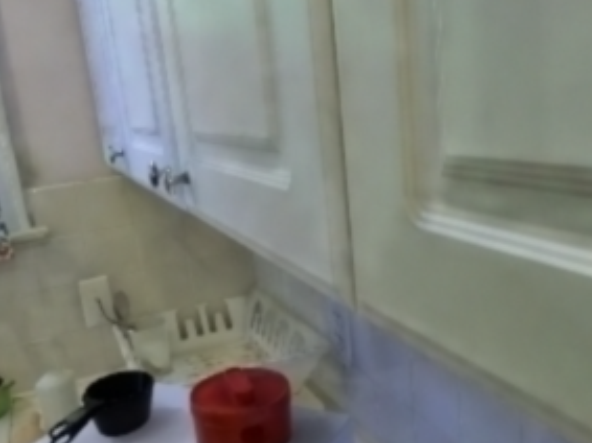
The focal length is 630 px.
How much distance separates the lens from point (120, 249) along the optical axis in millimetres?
1405

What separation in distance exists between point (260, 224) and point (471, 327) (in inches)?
8.98

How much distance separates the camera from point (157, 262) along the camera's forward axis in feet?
4.734

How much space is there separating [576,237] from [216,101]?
345mm

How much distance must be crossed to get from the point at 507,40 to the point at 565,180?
4.4 cm

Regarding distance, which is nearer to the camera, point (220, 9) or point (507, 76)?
point (507, 76)

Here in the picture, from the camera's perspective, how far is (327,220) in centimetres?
33.3

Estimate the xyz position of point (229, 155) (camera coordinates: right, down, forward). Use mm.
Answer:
(-53, -50, 495)

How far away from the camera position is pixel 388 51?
0.252m

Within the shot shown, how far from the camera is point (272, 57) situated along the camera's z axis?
14.75 inches

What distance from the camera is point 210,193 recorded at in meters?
0.556

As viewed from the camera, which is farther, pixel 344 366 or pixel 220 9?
pixel 344 366

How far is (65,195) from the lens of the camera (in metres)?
1.344

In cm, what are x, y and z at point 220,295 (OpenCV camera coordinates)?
(-18.5, 18.2, 151.4)

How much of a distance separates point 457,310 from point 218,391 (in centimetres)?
54.7

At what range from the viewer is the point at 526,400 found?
8.38 inches
